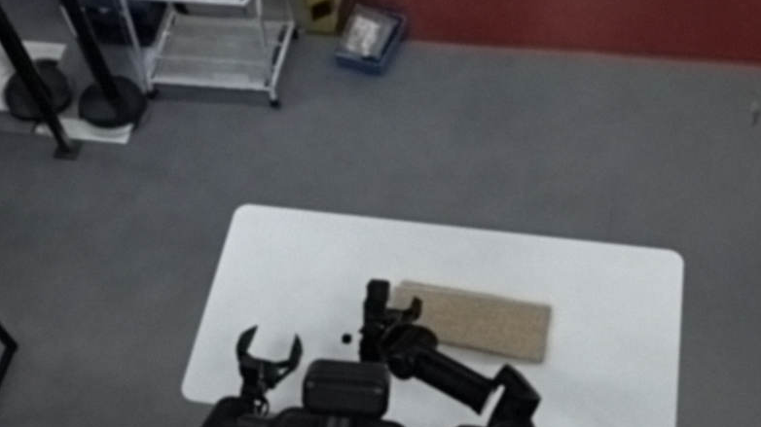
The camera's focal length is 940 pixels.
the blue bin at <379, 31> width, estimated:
0.2 meters
